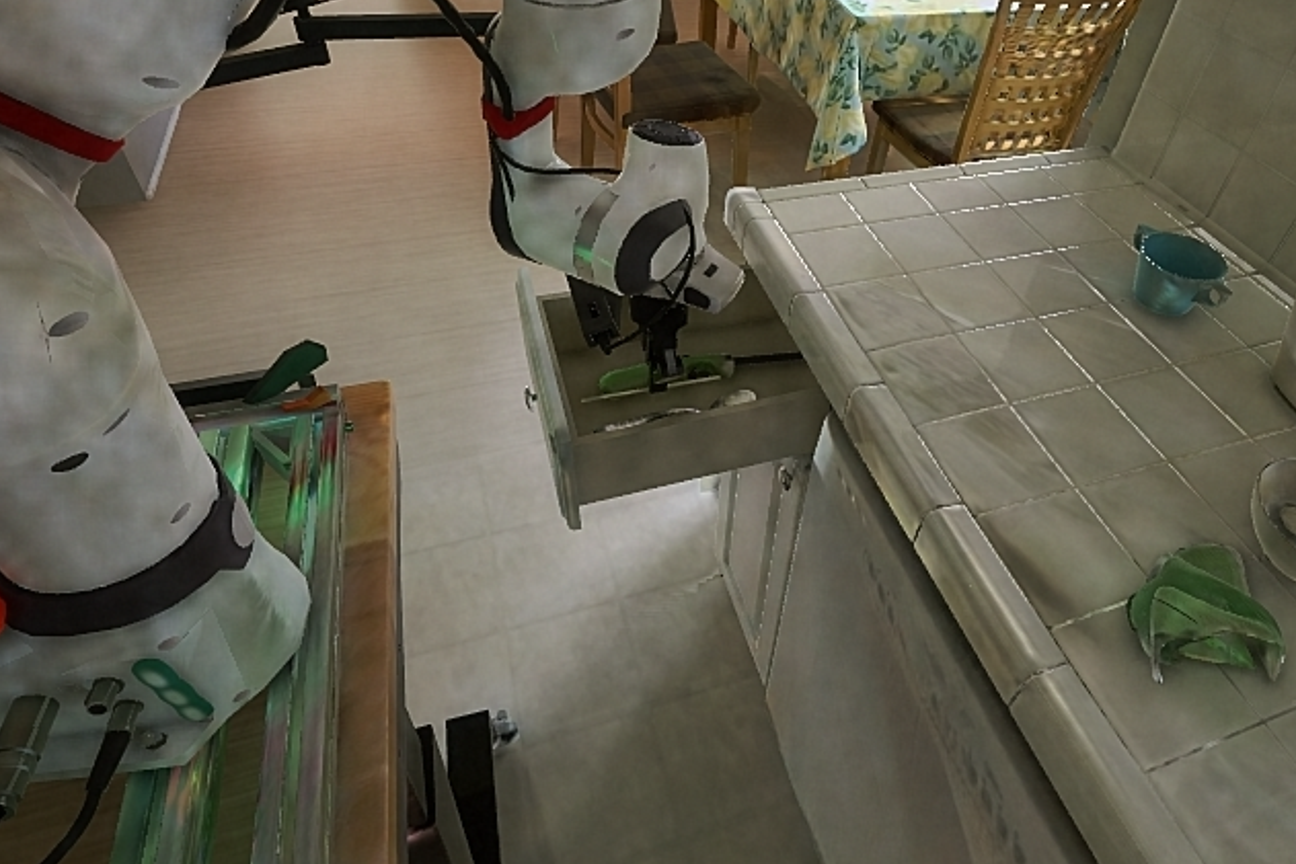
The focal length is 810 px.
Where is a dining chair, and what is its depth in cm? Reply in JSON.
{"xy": [925, 144], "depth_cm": 226.9}
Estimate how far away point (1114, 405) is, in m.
0.839
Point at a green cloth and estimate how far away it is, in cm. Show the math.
Location: (1206, 614)
Endpoints: (1146, 650), (1254, 601)
Size in the image = √((1254 - 1146)² + (650 - 601)²) = 119 px
Physical size ≈ 8.9 cm
Depth = focal length · physical size / size in the image = 810 · 8.9 / 119 = 60.6 cm
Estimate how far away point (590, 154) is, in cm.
265.3
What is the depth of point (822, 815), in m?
1.153
